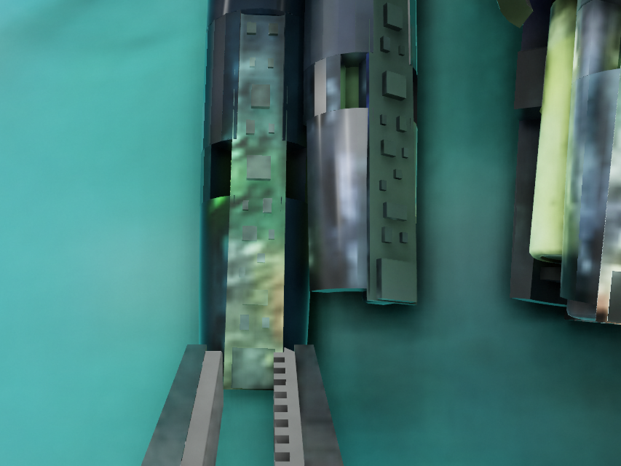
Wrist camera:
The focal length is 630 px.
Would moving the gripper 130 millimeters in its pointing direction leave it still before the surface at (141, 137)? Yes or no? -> no
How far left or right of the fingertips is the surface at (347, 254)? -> right: 19 millimeters
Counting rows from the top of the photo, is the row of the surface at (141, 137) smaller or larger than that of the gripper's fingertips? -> smaller
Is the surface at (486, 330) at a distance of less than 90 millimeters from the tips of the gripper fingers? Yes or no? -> yes
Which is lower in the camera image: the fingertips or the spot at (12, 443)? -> the spot at (12, 443)
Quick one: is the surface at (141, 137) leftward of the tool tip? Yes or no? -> yes
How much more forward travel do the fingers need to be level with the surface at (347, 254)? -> 12 millimeters
